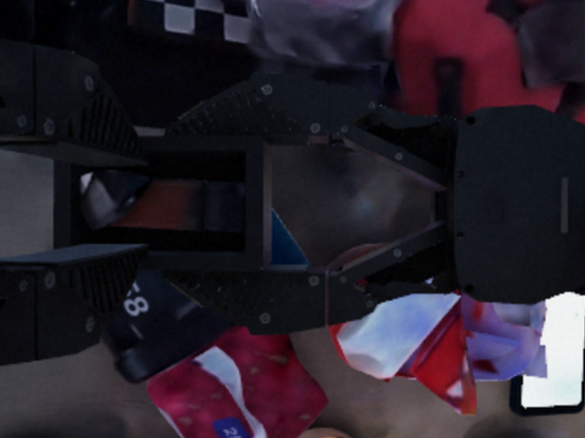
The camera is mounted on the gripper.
the pink tissue pack at (336, 12) observed depth (centimeters) = 58.7
farther from camera (the surface at (537, 256) vs the surface at (491, 316)) = surface at (491, 316)
depth to the surface at (4, 155) (centimeters) = 35.4
the surface at (584, 141) camera range (centimeters) = 18.9
depth to the surface at (105, 399) (centimeters) = 37.4
